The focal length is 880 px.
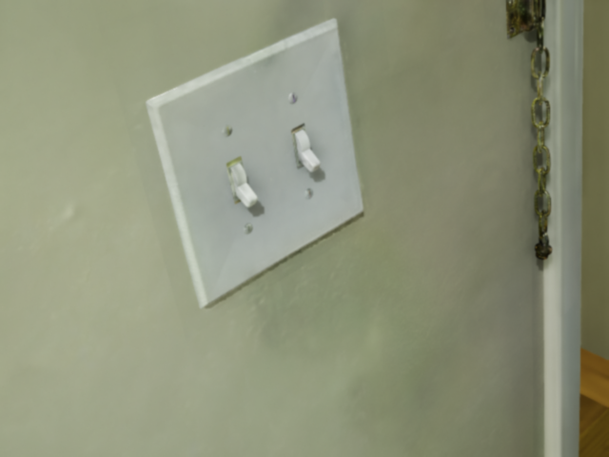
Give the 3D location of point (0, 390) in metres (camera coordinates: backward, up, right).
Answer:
(-0.423, -0.078, -0.146)

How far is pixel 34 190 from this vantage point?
15.89 inches

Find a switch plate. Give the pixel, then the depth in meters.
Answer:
[266, 109], 0.477 meters

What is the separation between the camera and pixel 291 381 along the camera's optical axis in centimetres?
56.3

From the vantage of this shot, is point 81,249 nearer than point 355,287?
Yes

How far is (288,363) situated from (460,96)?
20.9 cm

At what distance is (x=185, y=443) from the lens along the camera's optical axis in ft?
1.693

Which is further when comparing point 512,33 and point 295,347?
point 512,33

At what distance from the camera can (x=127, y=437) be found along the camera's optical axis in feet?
1.592

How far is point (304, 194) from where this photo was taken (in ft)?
1.692

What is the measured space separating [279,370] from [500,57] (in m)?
0.258

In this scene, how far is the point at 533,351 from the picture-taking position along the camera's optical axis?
75.7cm

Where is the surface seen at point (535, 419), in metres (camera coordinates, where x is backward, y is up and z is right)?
(-0.800, -0.173, 0.210)

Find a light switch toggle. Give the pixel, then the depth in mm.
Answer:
[313, 164], 497 mm

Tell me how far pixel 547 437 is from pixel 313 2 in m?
0.516

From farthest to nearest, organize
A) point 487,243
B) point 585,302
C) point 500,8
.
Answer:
point 585,302, point 487,243, point 500,8

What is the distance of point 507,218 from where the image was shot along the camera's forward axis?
2.186 feet

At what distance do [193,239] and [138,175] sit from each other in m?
0.050

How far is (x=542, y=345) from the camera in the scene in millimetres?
765

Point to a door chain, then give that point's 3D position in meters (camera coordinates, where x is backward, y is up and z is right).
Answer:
(541, 252), at (-0.681, -0.019, 0.184)
